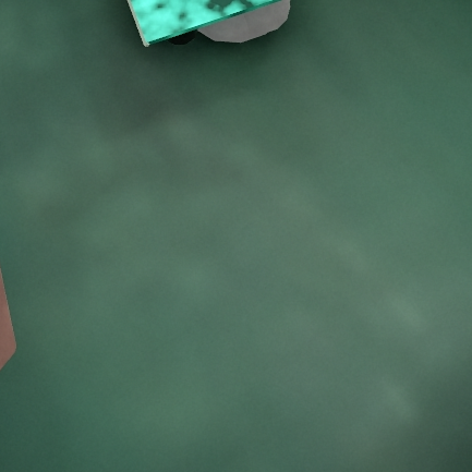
1. How far must I translate sideways so my jaws align with pixel (229, 17)?
left: 27 mm
2. For the fingers to point straight at pixel (142, 21), how much horizontal and vertical travel is needed?
left: 50 mm and up: 21 mm
3. By how much should the gripper move forward to bring its tips level with pixel (142, 21)?
114 mm
4. What's the range from the camera to pixel (229, 17)?
211 mm
